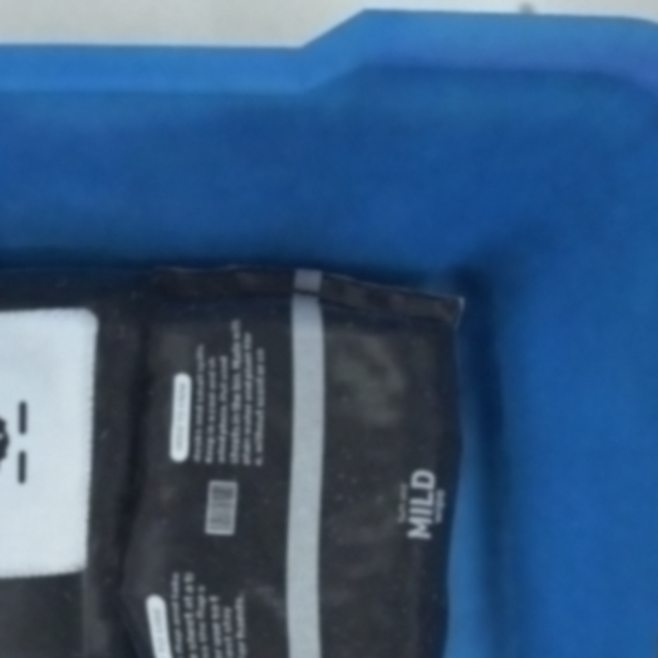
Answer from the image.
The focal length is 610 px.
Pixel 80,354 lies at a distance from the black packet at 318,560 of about 8cm.
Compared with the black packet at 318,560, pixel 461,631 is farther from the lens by 3cm.
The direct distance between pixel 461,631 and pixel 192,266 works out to 13cm.
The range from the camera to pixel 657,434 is 12cm.
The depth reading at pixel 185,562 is 14cm.
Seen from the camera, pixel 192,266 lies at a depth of 18cm.
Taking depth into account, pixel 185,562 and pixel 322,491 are 4cm apart.
